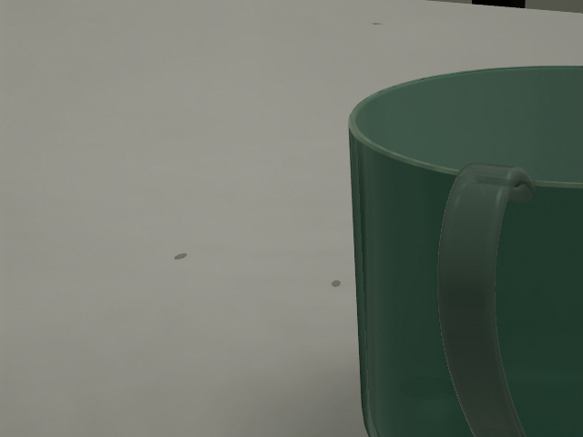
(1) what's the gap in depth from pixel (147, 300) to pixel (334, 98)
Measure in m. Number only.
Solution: 0.265
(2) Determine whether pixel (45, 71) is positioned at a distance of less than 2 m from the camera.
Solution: Yes
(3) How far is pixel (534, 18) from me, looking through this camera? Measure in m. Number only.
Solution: 1.071
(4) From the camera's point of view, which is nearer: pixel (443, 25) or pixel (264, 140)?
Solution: pixel (264, 140)
